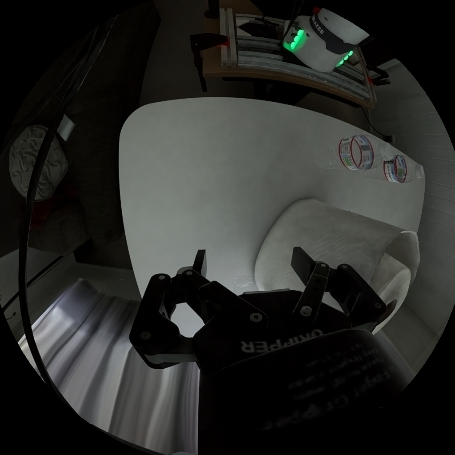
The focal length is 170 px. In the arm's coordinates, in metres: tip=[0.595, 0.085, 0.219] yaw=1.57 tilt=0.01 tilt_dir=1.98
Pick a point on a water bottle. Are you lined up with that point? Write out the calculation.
Water bottle: at (356, 154)
Going straight down, the gripper lands at: (233, 210)
Error right in the picture ≈ 0.189 m
Error up in the picture ≈ 0.126 m
Picture right, in the arm's axes = (cos(yaw), sin(yaw)) = (cos(1.57), sin(1.57)) = (0.001, 1.000)
Picture up, in the arm's axes = (-sin(yaw), cos(yaw)) = (-1.000, 0.001)
Move = error right × picture right + error up × picture up = 0.189 × (0.001, 1.000) + 0.126 × (-1.000, 0.001) = (-0.126, 0.189) m
New position = tip + move = (0.595, 0.085) + (-0.126, 0.189) = (0.469, 0.274) m
Length of the move = √((-0.126)² + 0.189²) = 0.227 m
Lined up (within 0.02 m)? 0.227 ≥ 0.02, so no
